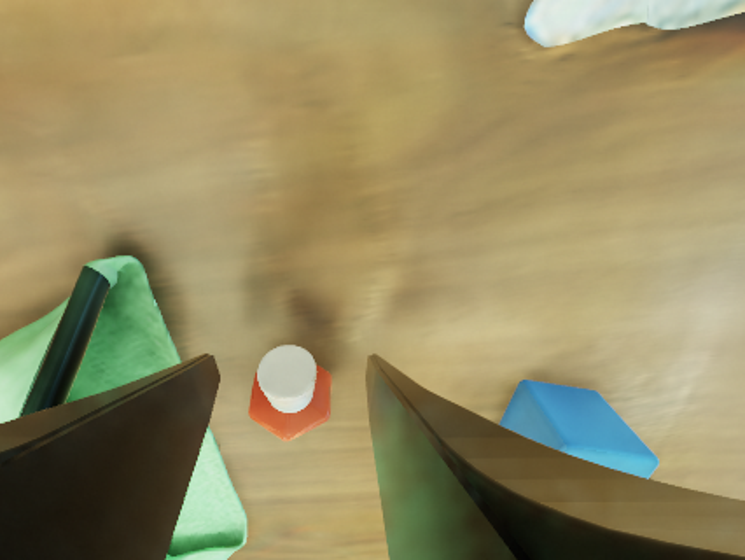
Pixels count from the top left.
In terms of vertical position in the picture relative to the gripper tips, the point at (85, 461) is further down.
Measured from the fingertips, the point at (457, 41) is 95 millimeters away.
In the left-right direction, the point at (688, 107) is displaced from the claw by 104 millimeters to the right.
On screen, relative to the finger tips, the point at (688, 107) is higher.
